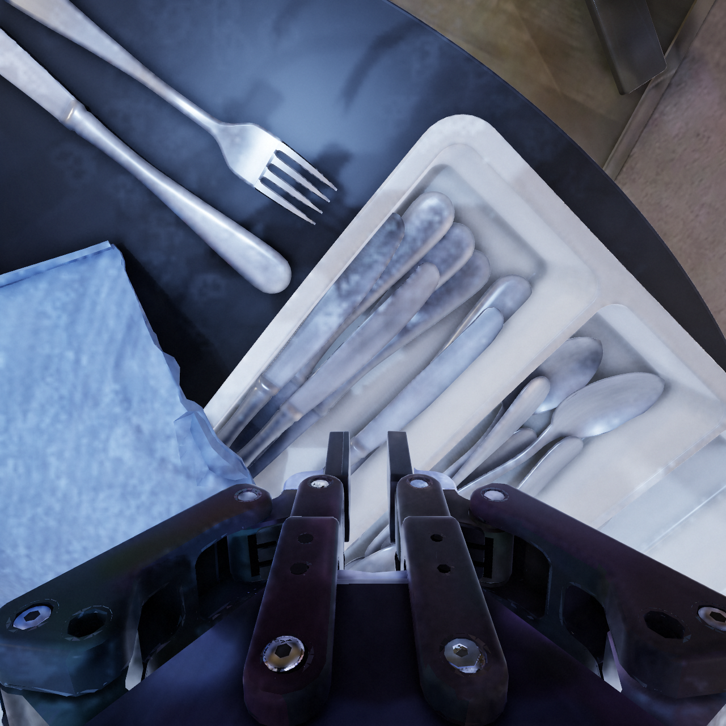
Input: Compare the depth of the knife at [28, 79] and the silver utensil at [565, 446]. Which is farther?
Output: the silver utensil
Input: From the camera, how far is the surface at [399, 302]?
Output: 22.6 centimetres
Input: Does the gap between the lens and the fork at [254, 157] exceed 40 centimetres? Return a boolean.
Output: false
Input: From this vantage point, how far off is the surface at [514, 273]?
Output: 23.2 centimetres
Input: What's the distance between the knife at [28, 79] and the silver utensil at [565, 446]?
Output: 31.0 centimetres
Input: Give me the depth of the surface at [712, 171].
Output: 90.6 centimetres
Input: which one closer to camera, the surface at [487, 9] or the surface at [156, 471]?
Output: the surface at [156, 471]
